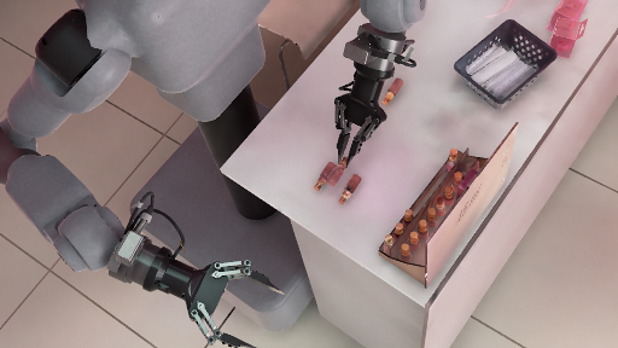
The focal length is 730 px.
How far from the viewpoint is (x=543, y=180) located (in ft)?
5.542

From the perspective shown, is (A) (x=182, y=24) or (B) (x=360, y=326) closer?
(A) (x=182, y=24)

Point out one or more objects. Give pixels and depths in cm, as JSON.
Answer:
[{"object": "display rack", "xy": [437, 242], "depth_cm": 108.7}, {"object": "pink box", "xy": [560, 39], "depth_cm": 134.8}, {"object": "small bottle", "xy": [333, 181], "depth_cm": 127.0}, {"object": "black plastic basket", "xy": [507, 39], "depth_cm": 139.4}]

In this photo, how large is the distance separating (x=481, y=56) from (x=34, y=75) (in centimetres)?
79.1

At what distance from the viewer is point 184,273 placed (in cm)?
105.9

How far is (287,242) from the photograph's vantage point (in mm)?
1836

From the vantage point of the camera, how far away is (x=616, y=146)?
2.137m

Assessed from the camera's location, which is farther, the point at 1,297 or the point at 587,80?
the point at 1,297

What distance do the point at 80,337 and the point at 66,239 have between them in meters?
1.114

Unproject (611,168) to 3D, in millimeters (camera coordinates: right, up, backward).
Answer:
(878, 16, -2107)

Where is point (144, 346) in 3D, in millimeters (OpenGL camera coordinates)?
(-458, -478, -2017)

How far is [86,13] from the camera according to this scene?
41.50 inches

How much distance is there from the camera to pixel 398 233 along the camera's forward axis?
3.961 feet

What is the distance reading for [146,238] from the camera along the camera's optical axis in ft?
3.558

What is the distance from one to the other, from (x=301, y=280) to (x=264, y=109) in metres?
0.512

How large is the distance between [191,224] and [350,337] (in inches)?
20.80

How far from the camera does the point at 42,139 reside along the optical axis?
2.378m

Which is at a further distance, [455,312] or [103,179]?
[103,179]
